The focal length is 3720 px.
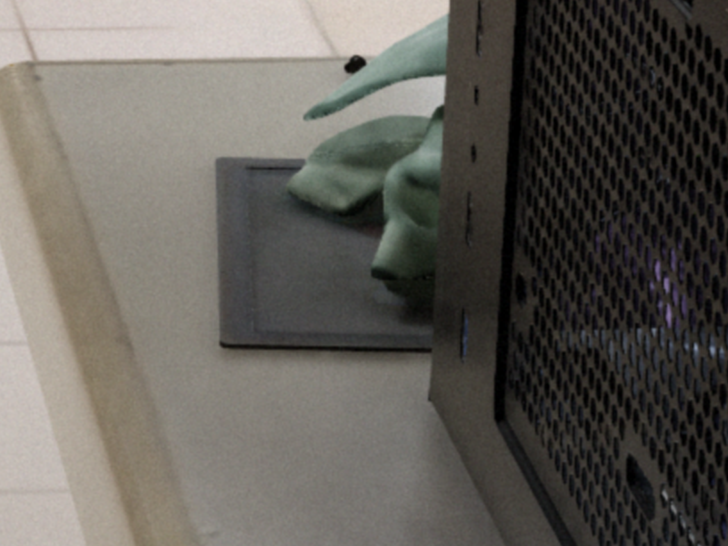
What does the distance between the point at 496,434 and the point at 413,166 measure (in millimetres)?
166

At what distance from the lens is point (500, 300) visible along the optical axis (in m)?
0.867

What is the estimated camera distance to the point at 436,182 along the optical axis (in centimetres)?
102.0

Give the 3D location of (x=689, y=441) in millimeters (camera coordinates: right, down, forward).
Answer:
(63, 32, 715)

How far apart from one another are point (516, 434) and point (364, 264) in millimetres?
184

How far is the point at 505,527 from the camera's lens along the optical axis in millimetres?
867

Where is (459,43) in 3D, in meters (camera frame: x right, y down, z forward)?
(0.023, -0.056, 0.903)

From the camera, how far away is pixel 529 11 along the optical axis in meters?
0.839

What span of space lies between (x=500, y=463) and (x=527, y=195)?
0.067 metres

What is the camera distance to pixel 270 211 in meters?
1.077

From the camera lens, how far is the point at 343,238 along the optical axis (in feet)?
3.474

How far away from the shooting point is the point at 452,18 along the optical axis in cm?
91.1

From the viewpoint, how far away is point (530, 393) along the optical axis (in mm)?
848

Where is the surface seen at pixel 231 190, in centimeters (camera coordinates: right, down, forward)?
(-3.9, -2.4, 109.2)

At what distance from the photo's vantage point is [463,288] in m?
0.907
